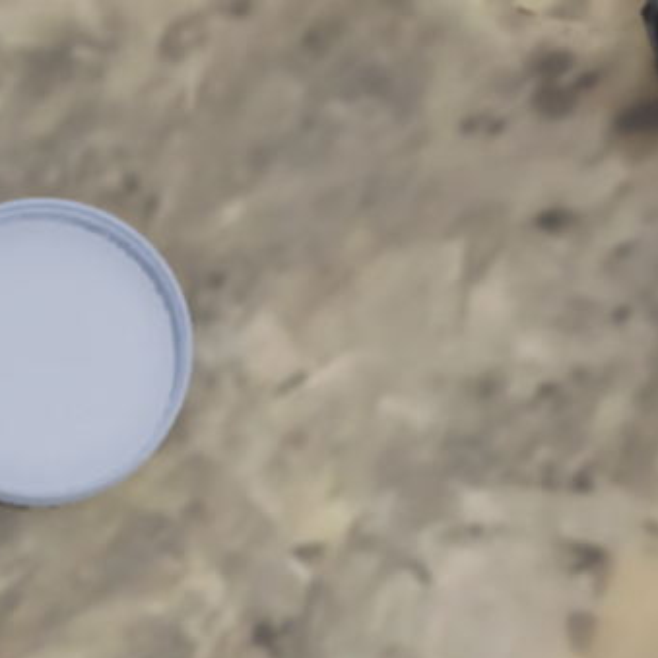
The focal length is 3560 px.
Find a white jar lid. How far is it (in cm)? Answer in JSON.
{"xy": [59, 379], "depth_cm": 81.4}
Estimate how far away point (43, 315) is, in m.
0.817
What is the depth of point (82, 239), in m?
0.820
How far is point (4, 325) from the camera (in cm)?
81.6
